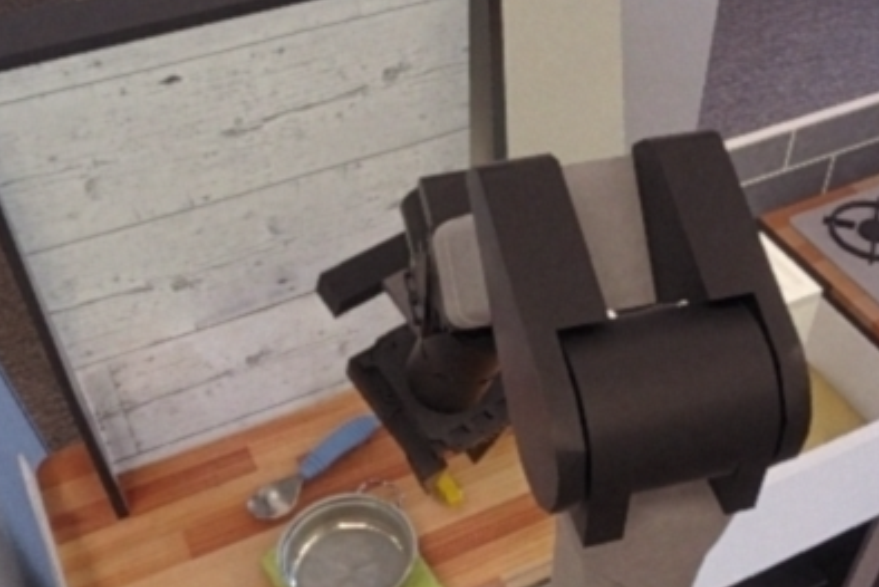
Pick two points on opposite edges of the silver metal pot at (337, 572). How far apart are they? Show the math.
Real size ≈ 9.9 cm
Edge pixels: (281, 580), (414, 534)
Size in the image = √((414 - 281)² + (580 - 534)²) = 141 px
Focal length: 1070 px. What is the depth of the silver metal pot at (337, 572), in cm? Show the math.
Depth = focal length × real size / size in the image = 1070 × 9.9 / 141 = 75.1 cm
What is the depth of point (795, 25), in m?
2.40
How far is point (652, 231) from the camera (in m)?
0.39
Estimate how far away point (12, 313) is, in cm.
174.1
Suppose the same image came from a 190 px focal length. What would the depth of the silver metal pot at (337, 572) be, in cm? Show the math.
Depth = focal length × real size / size in the image = 190 × 9.9 / 141 = 13.3 cm
